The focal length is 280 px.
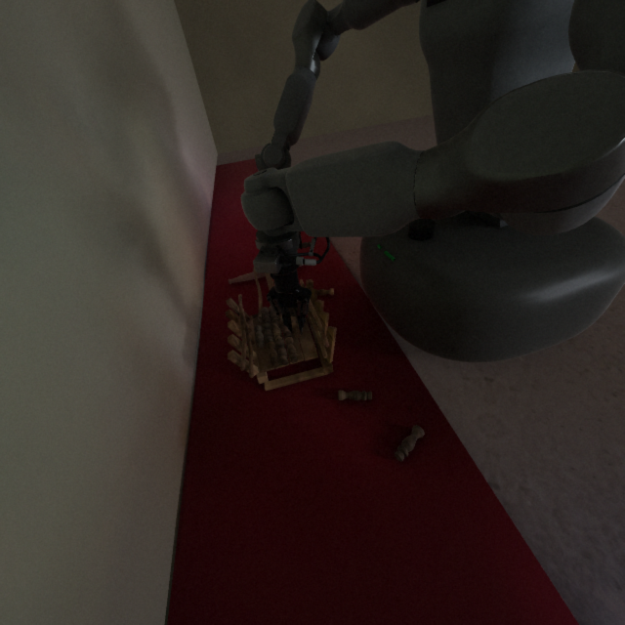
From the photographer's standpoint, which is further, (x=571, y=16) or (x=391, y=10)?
(x=391, y=10)

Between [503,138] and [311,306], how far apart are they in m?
0.566

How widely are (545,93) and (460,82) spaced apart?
1.157 ft

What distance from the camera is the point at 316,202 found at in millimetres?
368

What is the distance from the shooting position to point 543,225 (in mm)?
257

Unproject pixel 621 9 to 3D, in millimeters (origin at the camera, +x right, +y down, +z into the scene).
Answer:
(241, -236, 220)

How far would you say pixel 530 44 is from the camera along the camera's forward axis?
407 millimetres

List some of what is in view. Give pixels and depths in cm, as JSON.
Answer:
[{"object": "wooden cart", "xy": [243, 328], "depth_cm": 72.3}, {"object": "turned wooden spindle", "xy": [406, 442], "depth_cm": 54.7}]

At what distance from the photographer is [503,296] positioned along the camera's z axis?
0.528 metres

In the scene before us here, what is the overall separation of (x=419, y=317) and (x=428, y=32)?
50.5 cm

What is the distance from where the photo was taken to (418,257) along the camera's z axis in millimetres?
621

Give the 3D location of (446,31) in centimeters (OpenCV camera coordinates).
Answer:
(20.9, -43.7, 44.0)

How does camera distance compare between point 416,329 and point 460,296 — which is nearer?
point 460,296

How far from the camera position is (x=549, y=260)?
551 mm

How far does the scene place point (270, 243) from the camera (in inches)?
18.49

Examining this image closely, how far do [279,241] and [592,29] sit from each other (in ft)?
1.289

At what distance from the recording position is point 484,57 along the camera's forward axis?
0.427 meters
